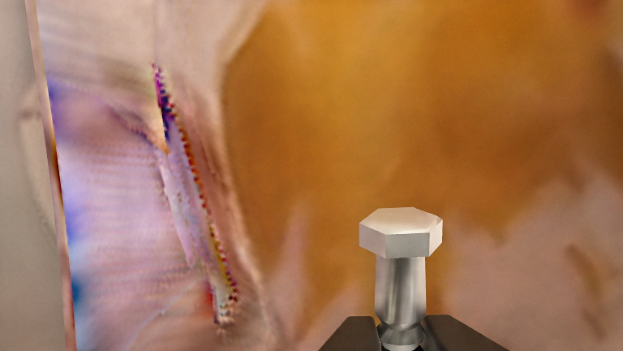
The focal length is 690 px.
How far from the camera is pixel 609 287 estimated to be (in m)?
0.153

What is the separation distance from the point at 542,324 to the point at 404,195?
0.044 meters

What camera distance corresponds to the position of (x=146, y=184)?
139 millimetres

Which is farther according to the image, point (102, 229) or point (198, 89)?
point (198, 89)

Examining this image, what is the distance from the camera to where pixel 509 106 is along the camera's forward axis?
144mm

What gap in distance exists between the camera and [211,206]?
0.151 meters

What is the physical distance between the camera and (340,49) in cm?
14.2

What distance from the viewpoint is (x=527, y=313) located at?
15.6cm

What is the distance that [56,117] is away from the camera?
0.118 meters

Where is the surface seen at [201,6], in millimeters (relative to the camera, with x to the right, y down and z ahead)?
(-22, -34, 140)

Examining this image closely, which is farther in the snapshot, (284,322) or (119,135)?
(284,322)

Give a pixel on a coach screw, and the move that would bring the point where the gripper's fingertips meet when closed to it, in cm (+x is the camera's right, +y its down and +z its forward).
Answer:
(397,315), offset (0.0, -0.7, -1.0)

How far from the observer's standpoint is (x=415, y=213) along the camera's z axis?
98mm

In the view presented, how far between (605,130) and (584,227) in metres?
0.022

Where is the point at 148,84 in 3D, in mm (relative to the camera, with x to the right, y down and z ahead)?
(-33, -18, 140)

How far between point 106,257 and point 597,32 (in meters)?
0.105
